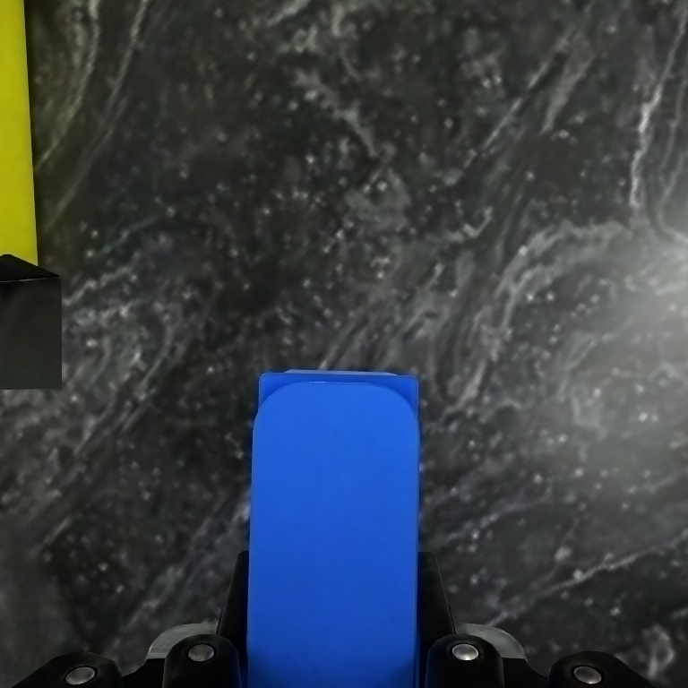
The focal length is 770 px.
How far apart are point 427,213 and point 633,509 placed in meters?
0.111

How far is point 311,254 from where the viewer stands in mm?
238

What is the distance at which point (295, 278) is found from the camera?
0.780ft

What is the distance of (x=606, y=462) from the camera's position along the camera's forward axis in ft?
0.774

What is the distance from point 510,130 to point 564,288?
0.171 feet

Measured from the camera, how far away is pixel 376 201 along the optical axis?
0.783 ft

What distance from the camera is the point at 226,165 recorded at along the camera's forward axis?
0.239 metres

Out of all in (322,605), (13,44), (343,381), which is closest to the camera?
(322,605)

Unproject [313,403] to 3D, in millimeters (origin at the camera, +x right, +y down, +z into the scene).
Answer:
(-5, 10, 131)

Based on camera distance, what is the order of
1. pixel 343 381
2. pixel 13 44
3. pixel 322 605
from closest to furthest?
pixel 322 605
pixel 343 381
pixel 13 44

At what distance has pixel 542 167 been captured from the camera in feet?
0.785

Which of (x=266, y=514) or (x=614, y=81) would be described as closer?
(x=266, y=514)

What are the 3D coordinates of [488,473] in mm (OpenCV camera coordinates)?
(44, 40, 236)

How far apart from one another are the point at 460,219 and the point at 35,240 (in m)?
0.131

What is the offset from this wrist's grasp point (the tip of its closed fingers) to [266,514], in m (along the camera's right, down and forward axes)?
(-0.011, -0.026, -0.044)

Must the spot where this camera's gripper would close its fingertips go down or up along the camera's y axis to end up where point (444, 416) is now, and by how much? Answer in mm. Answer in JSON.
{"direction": "up", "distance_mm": 33}

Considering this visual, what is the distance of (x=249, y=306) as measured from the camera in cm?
23.7

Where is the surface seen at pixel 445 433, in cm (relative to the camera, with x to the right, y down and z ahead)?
(3.1, 2.7, 23.6)

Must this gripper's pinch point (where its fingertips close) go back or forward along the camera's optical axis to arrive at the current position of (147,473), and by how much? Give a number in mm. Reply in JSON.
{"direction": "forward", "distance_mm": 61}

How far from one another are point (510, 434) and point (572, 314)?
0.042 m

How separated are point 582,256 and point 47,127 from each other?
0.171 metres

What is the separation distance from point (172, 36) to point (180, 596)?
173mm

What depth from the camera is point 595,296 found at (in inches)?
9.37

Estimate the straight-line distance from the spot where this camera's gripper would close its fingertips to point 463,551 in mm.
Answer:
72

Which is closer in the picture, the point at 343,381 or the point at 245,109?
the point at 343,381

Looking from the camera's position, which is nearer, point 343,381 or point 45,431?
point 343,381

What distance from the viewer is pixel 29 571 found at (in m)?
0.234
